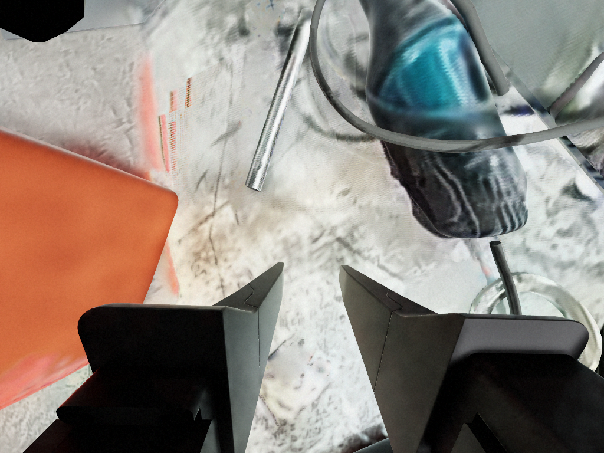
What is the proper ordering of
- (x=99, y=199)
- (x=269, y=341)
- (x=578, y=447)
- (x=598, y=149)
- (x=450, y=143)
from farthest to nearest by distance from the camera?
(x=598, y=149) > (x=99, y=199) > (x=450, y=143) > (x=269, y=341) > (x=578, y=447)

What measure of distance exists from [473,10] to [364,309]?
0.272m

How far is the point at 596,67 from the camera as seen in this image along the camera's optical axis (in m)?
0.200

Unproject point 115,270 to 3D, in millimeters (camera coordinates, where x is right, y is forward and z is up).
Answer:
(-202, 196, -48)

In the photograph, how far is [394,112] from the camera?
19.2 centimetres

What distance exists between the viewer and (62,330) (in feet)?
0.548

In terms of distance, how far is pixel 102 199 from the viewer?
0.558 feet

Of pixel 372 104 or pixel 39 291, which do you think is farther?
pixel 372 104

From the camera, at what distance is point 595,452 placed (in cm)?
2.5

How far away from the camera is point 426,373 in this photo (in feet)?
0.150

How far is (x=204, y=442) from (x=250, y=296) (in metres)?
0.035

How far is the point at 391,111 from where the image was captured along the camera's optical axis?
194 mm

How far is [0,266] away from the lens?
0.411 ft

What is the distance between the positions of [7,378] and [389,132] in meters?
0.378

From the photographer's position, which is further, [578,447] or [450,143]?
[450,143]

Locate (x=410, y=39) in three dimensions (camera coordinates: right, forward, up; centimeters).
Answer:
(10.4, 17.2, 17.8)

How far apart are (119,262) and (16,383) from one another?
0.110 meters
